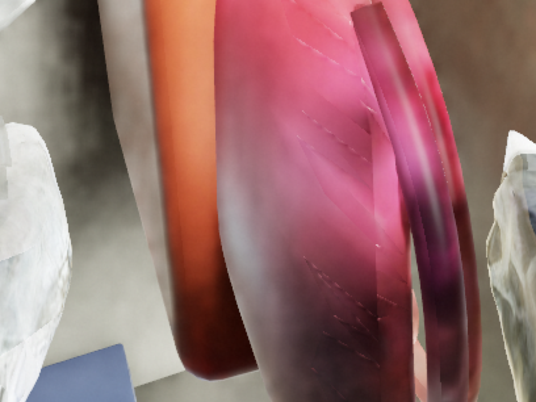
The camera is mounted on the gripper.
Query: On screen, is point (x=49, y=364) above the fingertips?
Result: No.
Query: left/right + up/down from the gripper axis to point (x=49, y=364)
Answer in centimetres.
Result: Left 10.4 centimetres, down 15.6 centimetres.
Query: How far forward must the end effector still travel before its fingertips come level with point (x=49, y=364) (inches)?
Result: 4.0 inches.
